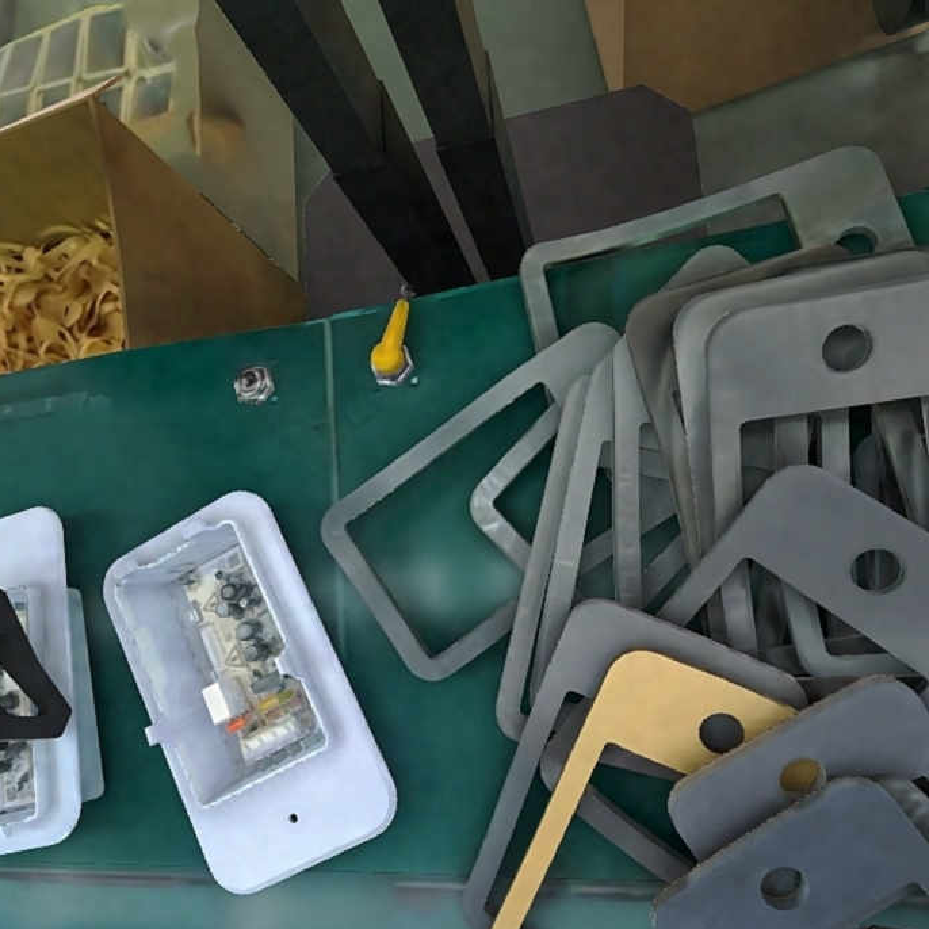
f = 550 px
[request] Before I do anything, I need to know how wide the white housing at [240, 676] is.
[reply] around 3.7 inches
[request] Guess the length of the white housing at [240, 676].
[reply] around 6.9 inches
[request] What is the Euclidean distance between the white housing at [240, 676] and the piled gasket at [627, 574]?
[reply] around 8.0 inches
